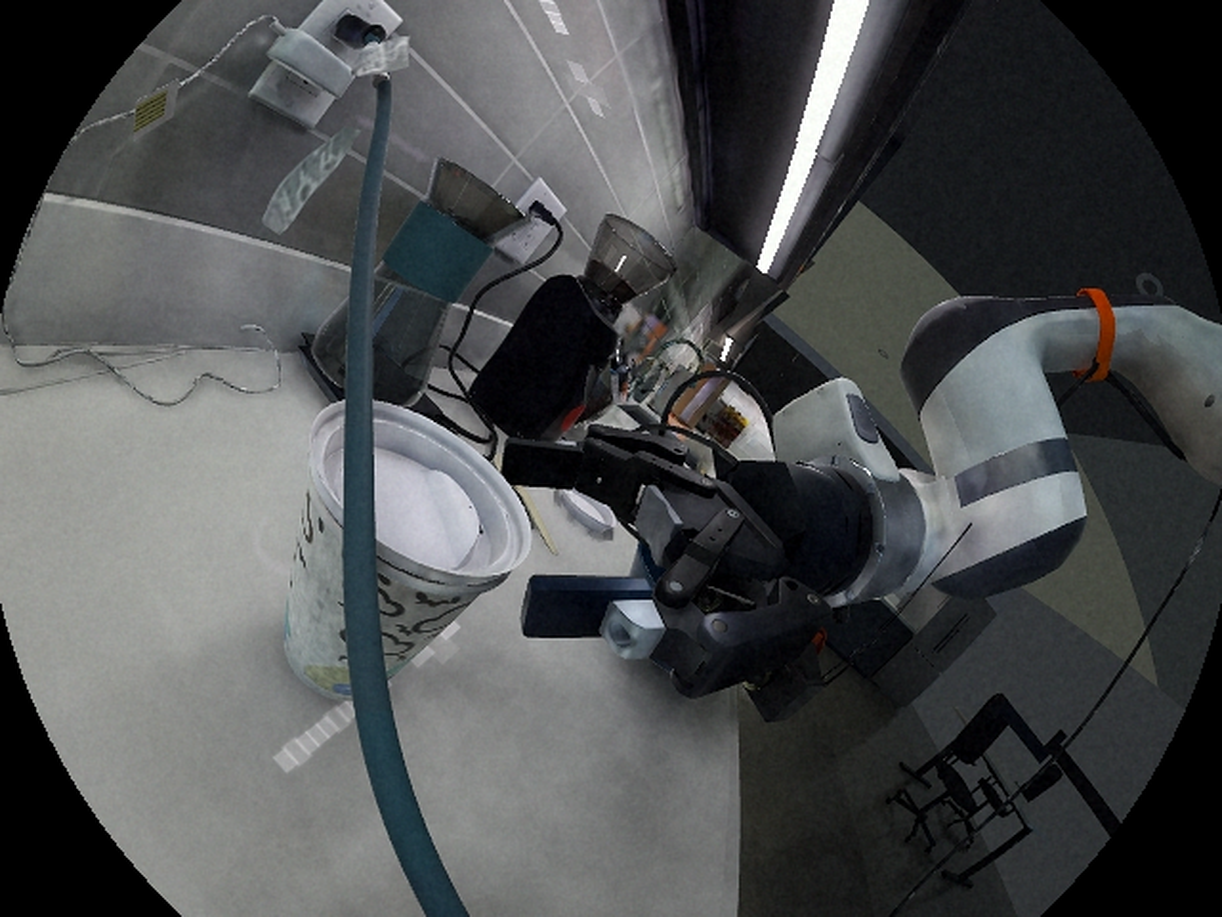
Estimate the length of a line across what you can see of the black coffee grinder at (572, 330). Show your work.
Physical size ≈ 14.3 cm
Opposite edges: (529, 298), (610, 359)
Size in the image = sqrt((610 - 529)^2 + (359 - 298)^2) = 101 px
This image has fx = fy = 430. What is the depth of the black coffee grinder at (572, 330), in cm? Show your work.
Distance from the camera = focal length * physical size / size in the image = 430 * 14.3 / 101 = 60.9 cm
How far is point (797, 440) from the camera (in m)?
0.249
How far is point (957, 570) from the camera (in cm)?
18.4
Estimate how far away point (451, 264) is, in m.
0.328
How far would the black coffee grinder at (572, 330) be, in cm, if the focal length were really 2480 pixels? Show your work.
Distance from the camera = focal length * physical size / size in the image = 2480 * 14.3 / 101 = 351.1 cm
